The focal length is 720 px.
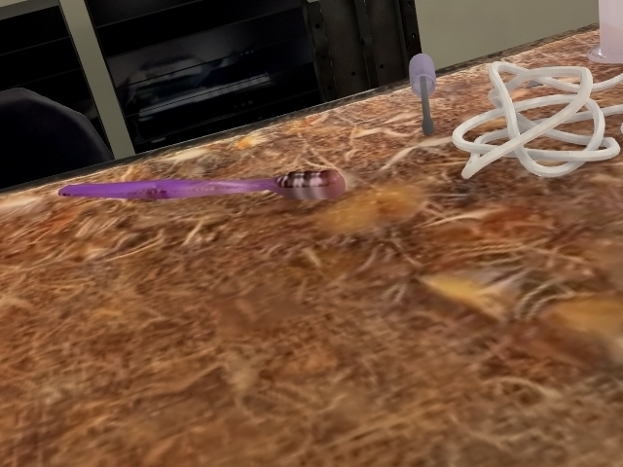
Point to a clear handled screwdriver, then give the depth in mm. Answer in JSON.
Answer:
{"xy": [421, 73], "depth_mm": 458}

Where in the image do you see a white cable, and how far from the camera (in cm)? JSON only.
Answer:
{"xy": [539, 127], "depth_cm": 29.4}

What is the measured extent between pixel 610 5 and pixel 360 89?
56.6 cm

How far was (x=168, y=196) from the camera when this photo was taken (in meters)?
0.380

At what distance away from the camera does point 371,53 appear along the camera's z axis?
3.064ft

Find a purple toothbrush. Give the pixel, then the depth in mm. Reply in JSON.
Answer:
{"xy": [313, 181], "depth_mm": 338}

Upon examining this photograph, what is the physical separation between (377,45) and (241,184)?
2.152 ft

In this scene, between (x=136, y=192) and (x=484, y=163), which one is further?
(x=136, y=192)

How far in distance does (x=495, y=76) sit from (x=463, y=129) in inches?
1.26

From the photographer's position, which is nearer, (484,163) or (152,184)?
(484,163)

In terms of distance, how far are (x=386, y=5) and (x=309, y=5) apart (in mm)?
115

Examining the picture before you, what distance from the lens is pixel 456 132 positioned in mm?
324

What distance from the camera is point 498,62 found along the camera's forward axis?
1.138ft

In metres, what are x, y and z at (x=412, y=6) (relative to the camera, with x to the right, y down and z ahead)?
(0.128, -0.288, 0.912)

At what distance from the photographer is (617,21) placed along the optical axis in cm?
43.2

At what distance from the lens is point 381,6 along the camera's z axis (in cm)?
94.2

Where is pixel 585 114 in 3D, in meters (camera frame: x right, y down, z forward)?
(0.136, -0.059, 0.357)

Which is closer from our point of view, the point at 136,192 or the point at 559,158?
the point at 559,158

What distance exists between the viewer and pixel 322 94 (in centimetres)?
95.3

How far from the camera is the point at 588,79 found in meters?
0.287
